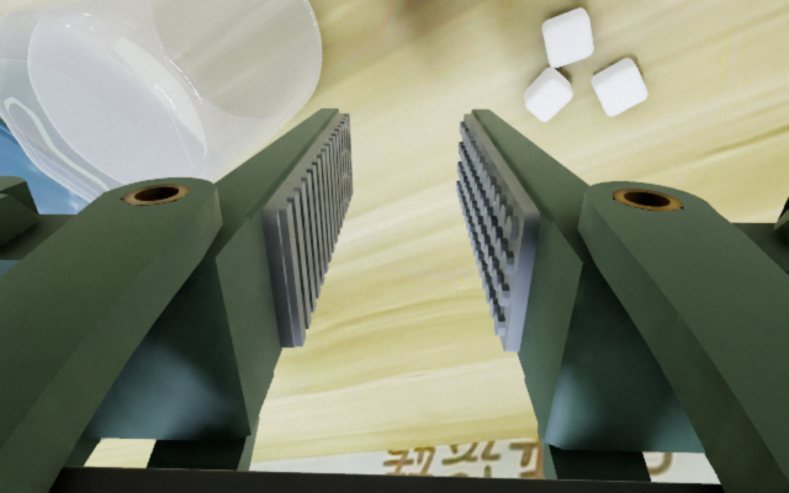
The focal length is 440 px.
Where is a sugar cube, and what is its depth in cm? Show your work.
Location: (617, 89)
Endpoints: (609, 66), (629, 107)
Size in the image = √((629 - 609)² + (107 - 66)²) = 46 px
True size ≈ 1.8 cm
Depth = focal length · true size / size in the image = 440 · 1.8 / 46 = 17.2 cm
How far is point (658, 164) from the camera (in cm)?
20.5
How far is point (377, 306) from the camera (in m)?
0.304
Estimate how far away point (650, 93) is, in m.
0.186
